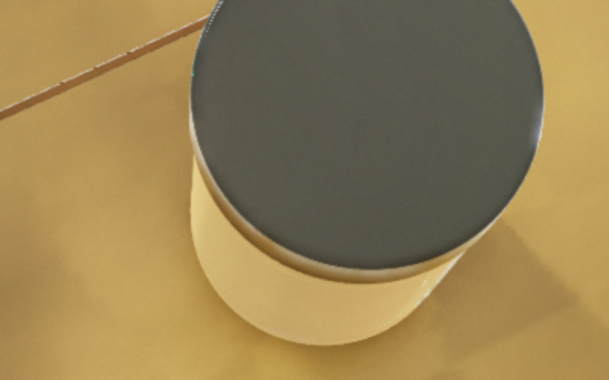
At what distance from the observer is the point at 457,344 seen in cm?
33.7

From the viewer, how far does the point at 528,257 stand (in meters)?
0.340

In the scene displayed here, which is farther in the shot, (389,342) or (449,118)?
(389,342)

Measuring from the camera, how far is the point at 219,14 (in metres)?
0.255

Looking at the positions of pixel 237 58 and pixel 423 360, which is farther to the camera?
pixel 423 360

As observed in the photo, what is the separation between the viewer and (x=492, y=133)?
254mm

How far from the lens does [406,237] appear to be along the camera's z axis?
0.251 meters

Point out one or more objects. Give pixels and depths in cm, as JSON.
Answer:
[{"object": "jar", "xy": [316, 136], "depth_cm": 25.3}]

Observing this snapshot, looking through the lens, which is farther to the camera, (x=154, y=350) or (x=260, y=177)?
(x=154, y=350)

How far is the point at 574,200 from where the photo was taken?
34.2 centimetres

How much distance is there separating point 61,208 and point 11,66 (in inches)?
0.99

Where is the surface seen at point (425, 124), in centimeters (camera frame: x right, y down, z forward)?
(1.5, -0.8, 25.4)

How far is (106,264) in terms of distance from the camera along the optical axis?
336 millimetres

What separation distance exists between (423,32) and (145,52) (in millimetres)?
96

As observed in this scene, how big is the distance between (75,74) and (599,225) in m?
0.090

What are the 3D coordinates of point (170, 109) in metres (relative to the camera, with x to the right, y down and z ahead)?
(-0.022, -0.013, 0.341)

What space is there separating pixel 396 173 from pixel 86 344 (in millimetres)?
97

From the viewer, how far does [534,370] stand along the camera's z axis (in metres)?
0.337
